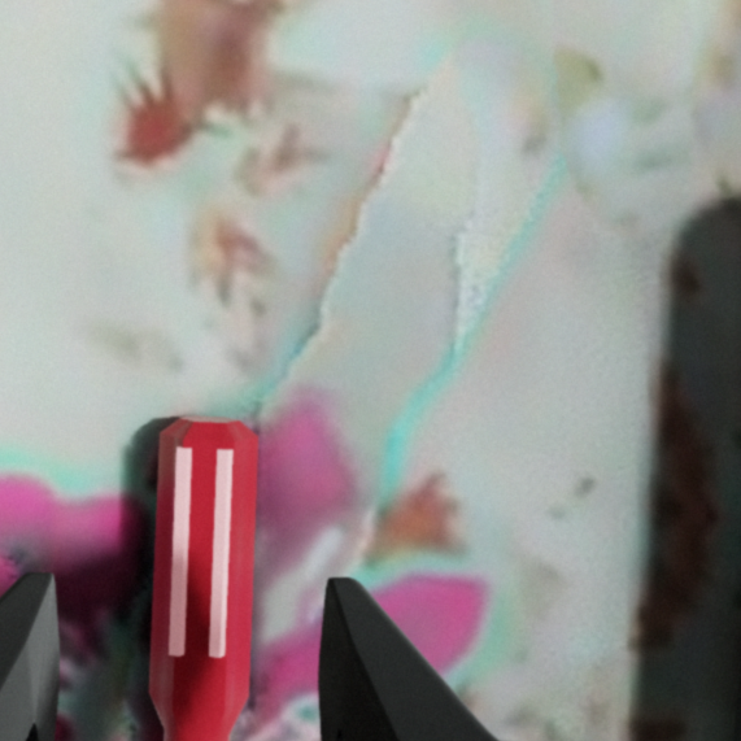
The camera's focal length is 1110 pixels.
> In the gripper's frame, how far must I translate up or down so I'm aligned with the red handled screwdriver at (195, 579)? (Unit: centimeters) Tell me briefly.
Move 1.2 centimeters down.
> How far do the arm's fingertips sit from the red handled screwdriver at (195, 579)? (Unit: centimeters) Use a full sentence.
Measured from the fingertips, the red handled screwdriver at (195, 579) is 2.3 centimeters away.
